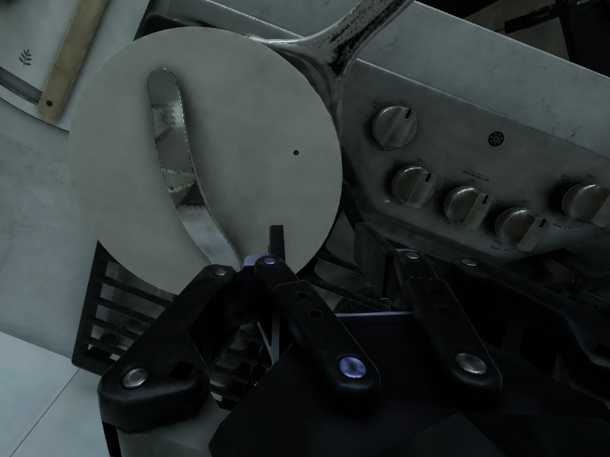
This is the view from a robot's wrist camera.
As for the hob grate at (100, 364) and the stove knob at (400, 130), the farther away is the hob grate.
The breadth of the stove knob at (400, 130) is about 4 centimetres.
